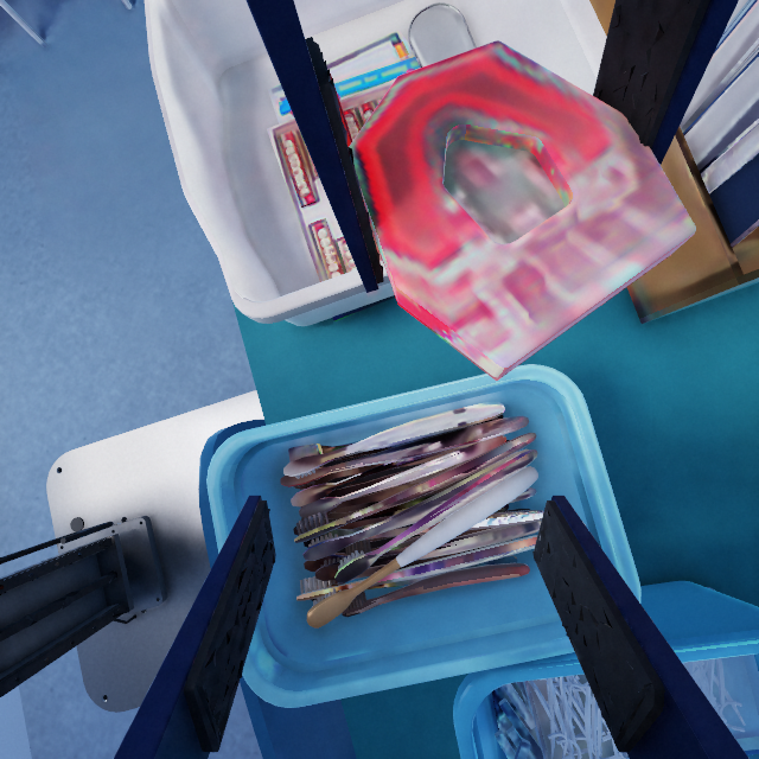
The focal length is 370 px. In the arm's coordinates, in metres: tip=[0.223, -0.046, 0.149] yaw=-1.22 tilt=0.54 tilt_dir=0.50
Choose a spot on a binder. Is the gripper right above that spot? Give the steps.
Binder: at (735, 100)
Where the gripper would land: (409, 463)
Error right in the image ≈ 0.181 m
Error up in the image ≈ 0.210 m
Image right, in the arm's axes = (cos(yaw), sin(yaw)) = (cos(-1.22), sin(-1.22)) = (0.344, -0.939)
Image up, in the arm's axes = (-sin(yaw), cos(yaw)) = (0.939, 0.344)
Move = error right · image right + error up · image up = 0.181 · (0.344, -0.939) + 0.210 · (0.939, 0.344) = (0.259, -0.098) m
Target = tip + move = (0.223, -0.046) + (0.259, -0.098) = (0.482, -0.144) m
Length of the move = √(0.259² + (-0.098)²) = 0.277 m
Lined up (within 0.02 m)? 0.277 ≥ 0.02, so no
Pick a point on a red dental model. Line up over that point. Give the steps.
Red dental model: at (473, 234)
Where the gripper would land: (409, 463)
Error right in the image ≈ 0.018 m
Error up in the image ≈ 0.080 m
Image right, in the arm's axes = (cos(yaw), sin(yaw)) = (cos(-1.22), sin(-1.22)) = (0.344, -0.939)
Image up, in the arm's axes = (-sin(yaw), cos(yaw)) = (0.939, 0.344)
Move = error right · image right + error up · image up = 0.018 · (0.344, -0.939) + 0.080 · (0.939, 0.344) = (0.081, 0.011) m
Target = tip + move = (0.223, -0.046) + (0.081, 0.011) = (0.304, -0.035) m
Length of the move = √(0.081² + 0.011²) = 0.082 m
Already lined up (within 0.02 m)? 0.082 ≥ 0.02, so no
